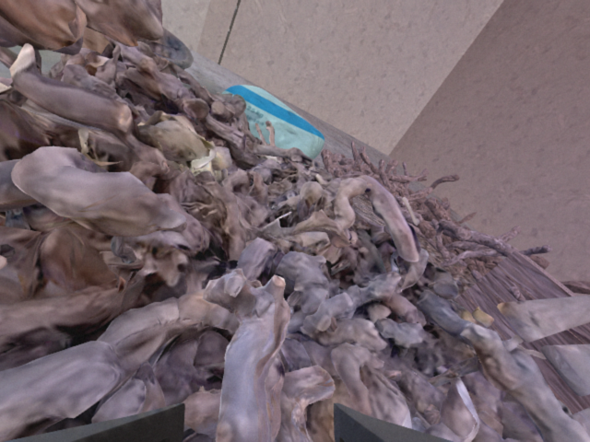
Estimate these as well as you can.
Q: How much larger is the depth of the spot at pixel [15, 205] than that of the spot at pixel [351, 432]?
A: Just about 94 millimetres.
Q: Does the camera see the spot at pixel [491, 341] at a greater distance than the arched root near [405, 244]?
A: No.
Q: So is the spot at pixel [253, 345] further from the camera than 300 millimetres, would you say?
A: No.
Q: Which one is farther, camera-wise: the spot at pixel [305, 394] or the spot at pixel [209, 140]?
A: the spot at pixel [209, 140]
